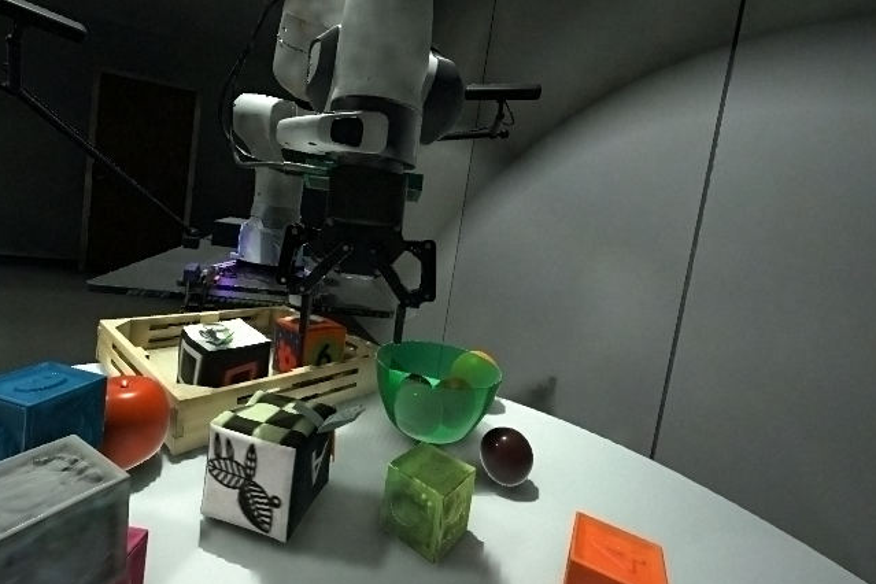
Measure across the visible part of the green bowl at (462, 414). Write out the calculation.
Actual span ≈ 12.9 cm
Edges: (377, 381), (491, 404)
Span in the image = √((491 - 377)² + (404 - 381)²) = 116 px
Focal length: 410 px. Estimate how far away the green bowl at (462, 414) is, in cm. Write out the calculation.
Distance from the camera = focal length · actual span / span in the image = 410 · 12.9 / 116 = 45.6 cm
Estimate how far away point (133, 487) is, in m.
0.342
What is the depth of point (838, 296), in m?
0.832
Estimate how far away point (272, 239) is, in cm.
95.6
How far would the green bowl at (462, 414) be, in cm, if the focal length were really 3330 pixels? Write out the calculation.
Distance from the camera = focal length · actual span / span in the image = 3330 · 12.9 / 116 = 370.3 cm
